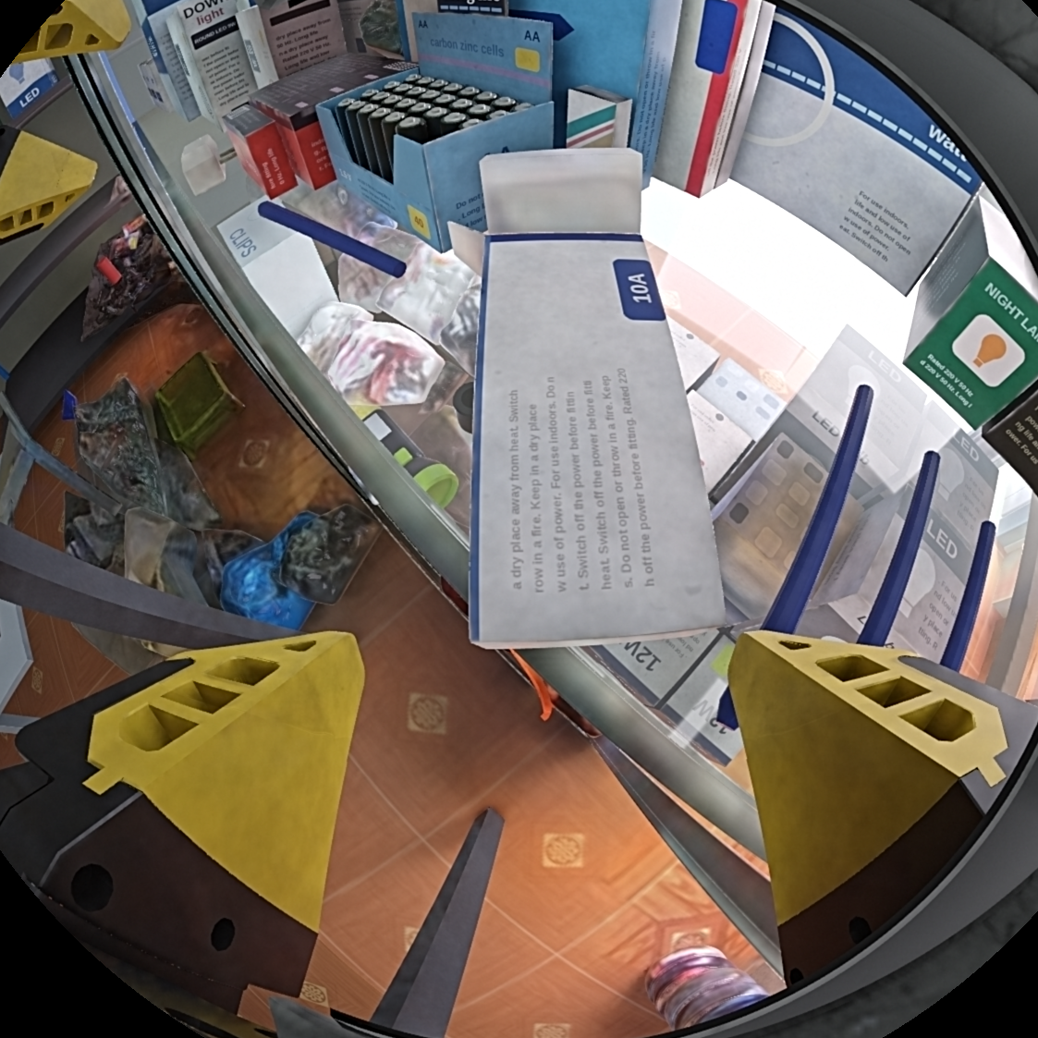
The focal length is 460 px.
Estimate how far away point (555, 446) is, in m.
0.113
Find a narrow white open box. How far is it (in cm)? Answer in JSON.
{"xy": [555, 478], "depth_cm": 11.0}
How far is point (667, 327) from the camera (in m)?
0.132
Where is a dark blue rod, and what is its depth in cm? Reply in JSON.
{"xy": [809, 574], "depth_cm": 11.6}
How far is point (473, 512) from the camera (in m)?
0.106
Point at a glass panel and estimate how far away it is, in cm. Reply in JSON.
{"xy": [133, 189], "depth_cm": 24.2}
